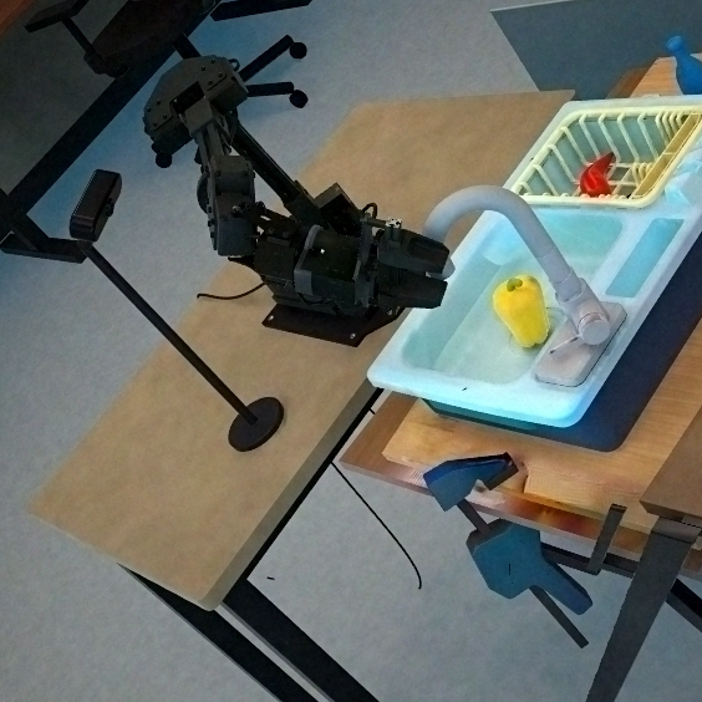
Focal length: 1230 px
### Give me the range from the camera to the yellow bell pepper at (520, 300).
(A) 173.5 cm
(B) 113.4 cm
(B) 113.4 cm

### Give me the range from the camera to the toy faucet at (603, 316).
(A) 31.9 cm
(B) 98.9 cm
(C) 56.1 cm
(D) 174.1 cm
(B) 98.9 cm

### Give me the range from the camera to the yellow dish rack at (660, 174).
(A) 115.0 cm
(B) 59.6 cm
(A) 115.0 cm

